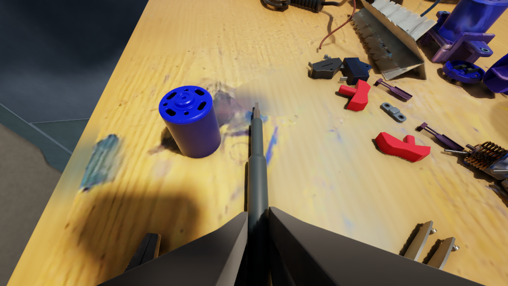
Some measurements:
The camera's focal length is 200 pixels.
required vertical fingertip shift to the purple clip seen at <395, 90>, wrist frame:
Up 6.4 cm.
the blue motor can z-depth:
10.3 cm.
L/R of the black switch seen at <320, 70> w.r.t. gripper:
Right.
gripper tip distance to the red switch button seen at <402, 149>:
9.2 cm.
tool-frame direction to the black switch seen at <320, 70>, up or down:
Up.
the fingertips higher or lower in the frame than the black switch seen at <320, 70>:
Lower.
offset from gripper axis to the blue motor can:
Left 3.1 cm and up 3.7 cm.
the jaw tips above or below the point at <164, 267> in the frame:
Above.
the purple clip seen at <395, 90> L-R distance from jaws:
Right 10.5 cm.
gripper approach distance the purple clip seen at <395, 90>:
7.0 cm.
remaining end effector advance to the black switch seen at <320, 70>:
8.0 cm.
